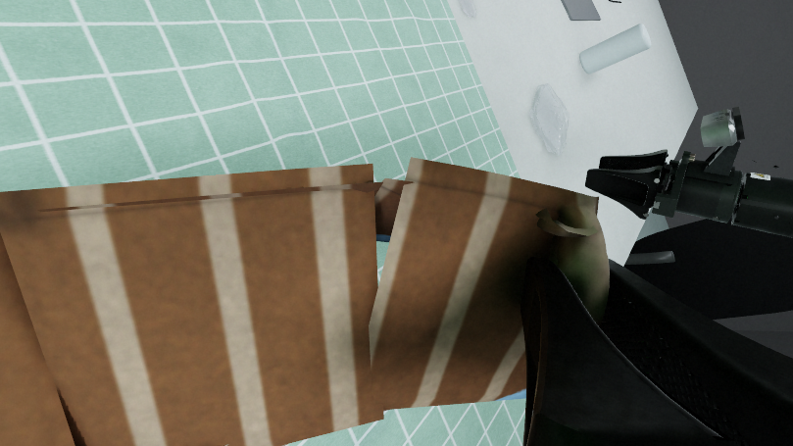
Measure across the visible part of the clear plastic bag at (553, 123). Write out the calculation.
Real size: about 12.3 cm
Edges: (536, 93), (566, 145)
Size in the image = sqrt((566 - 536)^2 + (145 - 93)^2) = 60 px
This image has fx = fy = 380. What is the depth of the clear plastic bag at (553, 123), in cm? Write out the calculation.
Distance from the camera = focal length * real size / size in the image = 380 * 12.3 / 60 = 77.9 cm
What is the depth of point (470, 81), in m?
0.604
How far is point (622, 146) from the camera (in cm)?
111.7
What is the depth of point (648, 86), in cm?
161.5
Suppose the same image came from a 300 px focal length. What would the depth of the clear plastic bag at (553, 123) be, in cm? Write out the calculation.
Distance from the camera = focal length * real size / size in the image = 300 * 12.3 / 60 = 61.5 cm
